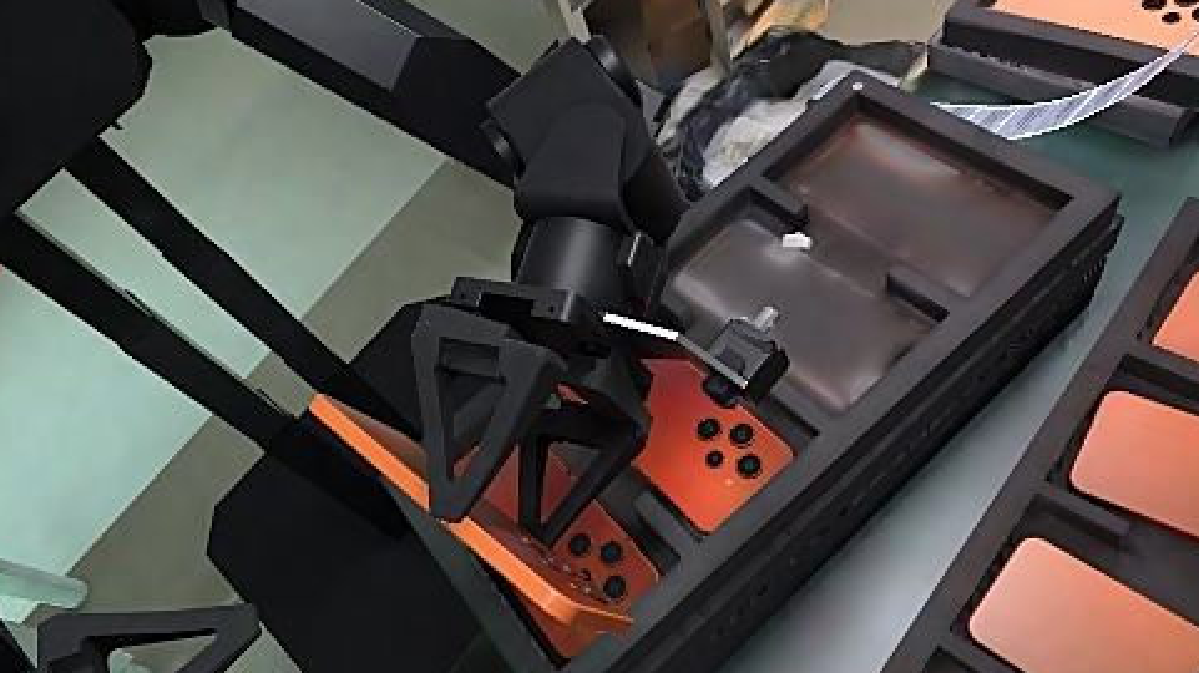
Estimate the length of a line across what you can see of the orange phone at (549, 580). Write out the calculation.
Real span ≈ 8.5 cm
Endpoints: (466, 517), (621, 635)
Apparent span = √((621 - 466)² + (635 - 517)²) = 195 px
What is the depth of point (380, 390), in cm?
145.0
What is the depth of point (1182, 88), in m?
0.64
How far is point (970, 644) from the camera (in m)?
0.48
